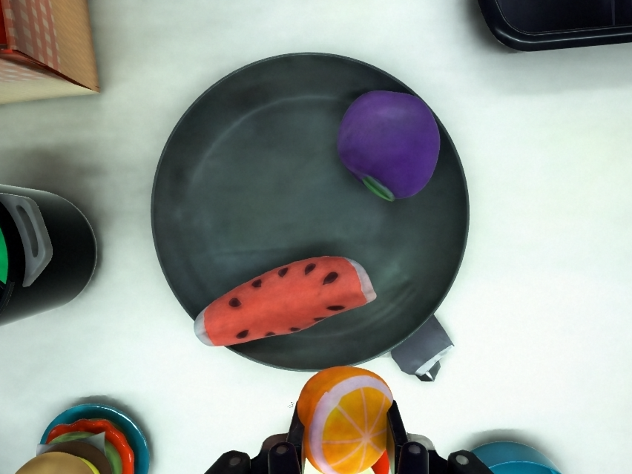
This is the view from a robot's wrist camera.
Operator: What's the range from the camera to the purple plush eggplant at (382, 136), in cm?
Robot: About 19.8 cm.
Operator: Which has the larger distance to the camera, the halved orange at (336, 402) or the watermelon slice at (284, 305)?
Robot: The watermelon slice.
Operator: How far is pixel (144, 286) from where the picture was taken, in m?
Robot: About 0.295 m.
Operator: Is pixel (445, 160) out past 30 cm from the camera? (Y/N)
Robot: N.
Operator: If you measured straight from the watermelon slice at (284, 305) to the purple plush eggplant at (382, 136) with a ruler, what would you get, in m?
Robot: About 0.136 m.
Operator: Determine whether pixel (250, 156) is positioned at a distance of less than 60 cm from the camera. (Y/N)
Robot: Y.
